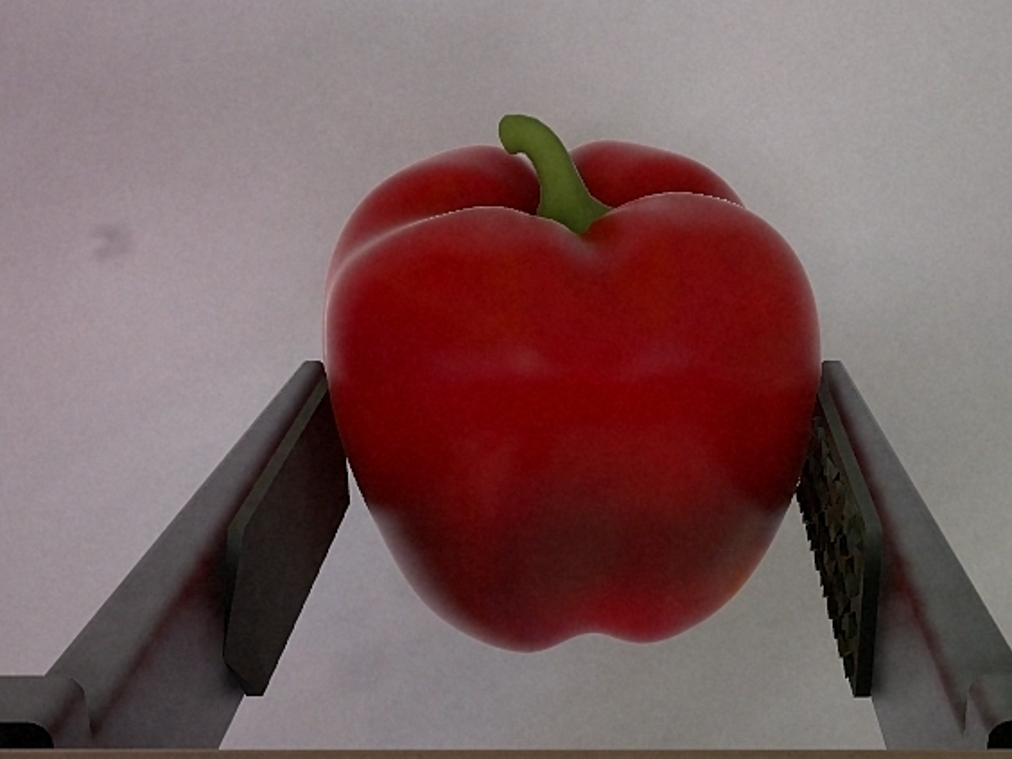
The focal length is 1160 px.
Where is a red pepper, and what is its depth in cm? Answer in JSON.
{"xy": [523, 379], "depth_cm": 15.1}
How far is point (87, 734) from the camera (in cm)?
10.4
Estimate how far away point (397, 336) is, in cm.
15.6
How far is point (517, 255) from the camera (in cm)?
15.7
